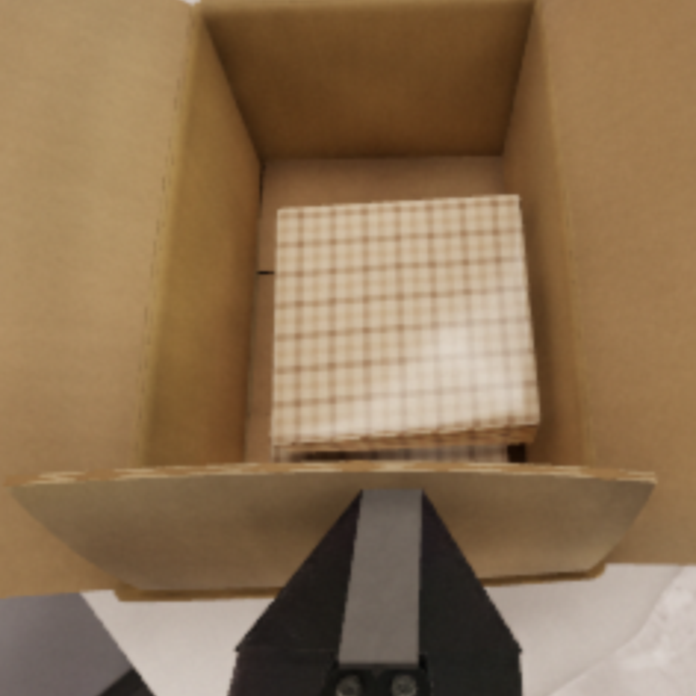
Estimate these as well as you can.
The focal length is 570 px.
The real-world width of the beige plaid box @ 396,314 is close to 10 cm.
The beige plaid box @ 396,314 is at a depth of 23 cm.
